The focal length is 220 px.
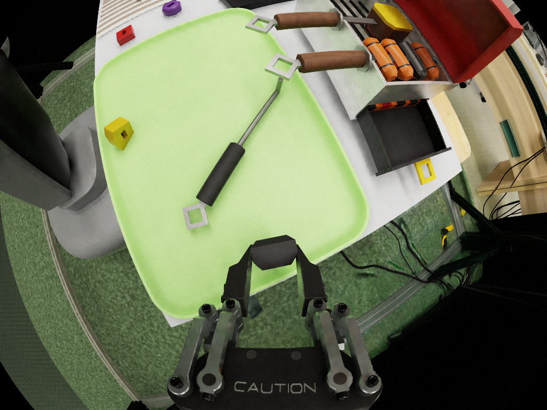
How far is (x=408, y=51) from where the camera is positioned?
0.17 metres

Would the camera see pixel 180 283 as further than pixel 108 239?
No

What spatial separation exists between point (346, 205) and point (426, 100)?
0.20 meters

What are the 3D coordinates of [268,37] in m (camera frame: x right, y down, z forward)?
(-0.007, -0.230, 0.235)

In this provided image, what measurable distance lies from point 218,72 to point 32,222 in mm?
1439

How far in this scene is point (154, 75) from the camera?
22.4 cm

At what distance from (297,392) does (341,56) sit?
23.3 centimetres

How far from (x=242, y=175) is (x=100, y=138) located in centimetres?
19.1

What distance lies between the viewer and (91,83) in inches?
31.14

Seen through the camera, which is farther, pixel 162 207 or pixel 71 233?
pixel 71 233

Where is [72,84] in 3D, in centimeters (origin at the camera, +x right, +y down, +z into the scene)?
(-124.0, -74.2, 77.2)

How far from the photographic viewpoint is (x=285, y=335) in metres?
0.82

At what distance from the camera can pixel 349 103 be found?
0.23 meters

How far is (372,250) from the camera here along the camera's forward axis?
2.935 ft

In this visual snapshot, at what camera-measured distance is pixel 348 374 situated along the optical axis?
65mm

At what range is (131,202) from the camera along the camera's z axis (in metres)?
0.21

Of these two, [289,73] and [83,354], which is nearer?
[289,73]
